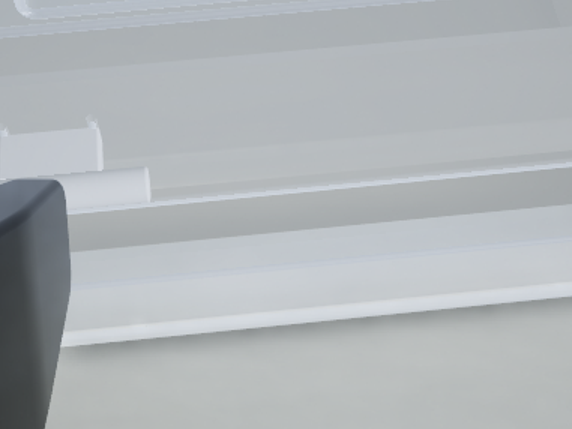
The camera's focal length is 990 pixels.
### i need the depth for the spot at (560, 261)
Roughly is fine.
About 0.25 m

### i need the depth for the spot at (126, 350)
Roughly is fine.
About 0.25 m

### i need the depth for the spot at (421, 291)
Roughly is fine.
About 0.25 m

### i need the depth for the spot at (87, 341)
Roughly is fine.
About 0.24 m

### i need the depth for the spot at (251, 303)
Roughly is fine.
About 0.24 m

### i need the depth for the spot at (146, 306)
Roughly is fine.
About 0.24 m

